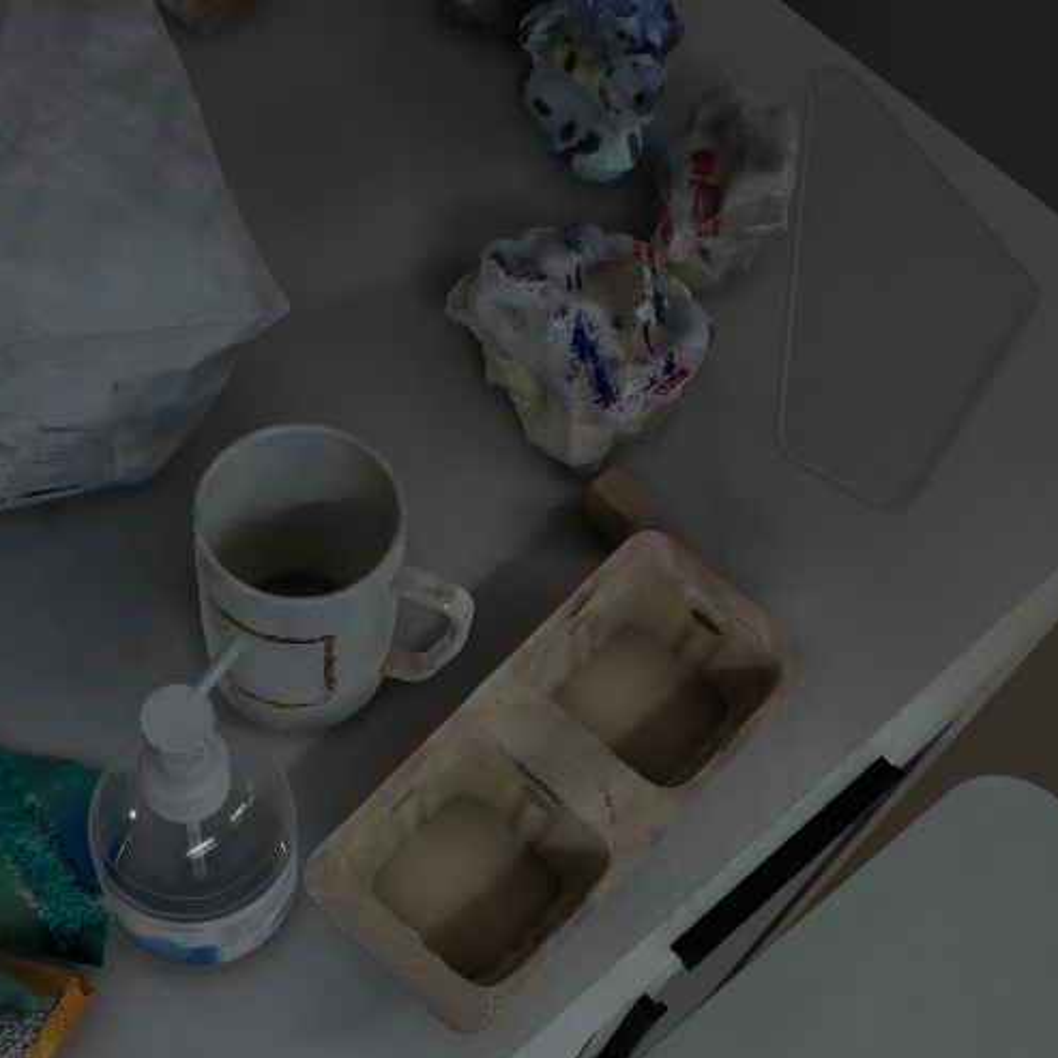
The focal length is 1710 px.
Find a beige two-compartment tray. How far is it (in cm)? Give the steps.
Position in the image: (507, 855)
Edge pixels: (472, 692), (645, 854)
Span in pixels = √((645 - 472)² + (854 - 692)²) = 237 px
Physical span ≈ 9.2 cm
Depth = focal length × physical span / span in pixels = 1710 × 9.2 / 237 = 66.4 cm
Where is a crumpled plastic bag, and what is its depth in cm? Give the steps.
Position in the image: (704, 192)
Edge pixels: (703, 299), (741, 85)
Span in pixels = √((741 - 703)² + (299 - 85)²) = 217 px
Physical span ≈ 10.1 cm
Depth = focal length × physical span / span in pixels = 1710 × 10.1 / 217 = 79.6 cm
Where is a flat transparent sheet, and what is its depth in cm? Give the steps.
Position in the image: (889, 277)
Edge pixels: (787, 281), (1038, 305)
Span in pixels = √((1038 - 787)² + (305 - 281)²) = 252 px
Physical span ≈ 11.9 cm
Depth = focal length × physical span / span in pixels = 1710 × 11.9 / 252 = 80.8 cm
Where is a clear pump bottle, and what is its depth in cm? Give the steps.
Position in the image: (224, 876)
Edge pixels: (88, 843), (289, 781)
Span in pixels = √((289 - 88)² + (843 - 781)²) = 210 px
Physical span ≈ 7.6 cm
Depth = focal length × physical span / span in pixels = 1710 × 7.6 / 210 = 61.9 cm
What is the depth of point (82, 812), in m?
0.700
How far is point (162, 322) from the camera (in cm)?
62.2
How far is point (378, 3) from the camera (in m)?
0.910
